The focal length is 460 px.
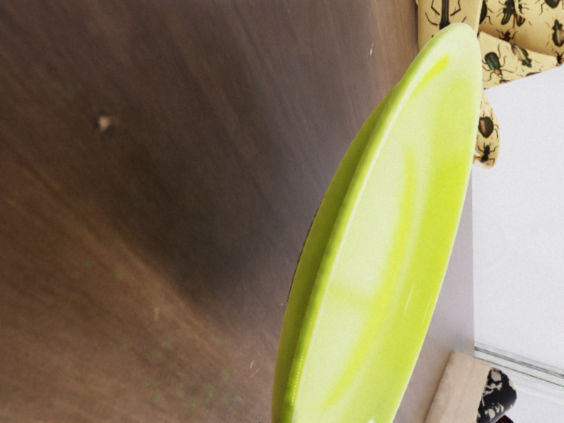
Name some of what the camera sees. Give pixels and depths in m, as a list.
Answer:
- green plate (390, 291): 0.185 m
- wooden compartment box (471, 373): 0.641 m

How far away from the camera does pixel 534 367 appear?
37.39 inches

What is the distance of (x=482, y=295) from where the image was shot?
84.0 cm

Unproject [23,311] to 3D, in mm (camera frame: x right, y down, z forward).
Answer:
(-58, 22, 103)

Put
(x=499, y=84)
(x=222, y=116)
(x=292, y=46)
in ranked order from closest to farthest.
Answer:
(x=222, y=116) → (x=292, y=46) → (x=499, y=84)

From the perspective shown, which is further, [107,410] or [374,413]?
[374,413]

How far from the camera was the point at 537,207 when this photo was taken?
59.8 cm

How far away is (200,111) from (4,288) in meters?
0.071

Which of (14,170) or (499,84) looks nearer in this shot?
(14,170)

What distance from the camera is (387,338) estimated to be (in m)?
0.191

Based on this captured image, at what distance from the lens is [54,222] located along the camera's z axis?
0.105 m

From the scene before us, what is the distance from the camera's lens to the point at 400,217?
0.551 feet

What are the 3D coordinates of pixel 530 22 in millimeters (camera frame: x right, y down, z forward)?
(204, -155, 378)

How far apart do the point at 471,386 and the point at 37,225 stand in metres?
0.650

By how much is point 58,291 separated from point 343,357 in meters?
0.088

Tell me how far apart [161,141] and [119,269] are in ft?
0.120

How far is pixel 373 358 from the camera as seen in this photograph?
183 millimetres

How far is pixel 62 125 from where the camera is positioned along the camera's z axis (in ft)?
0.336
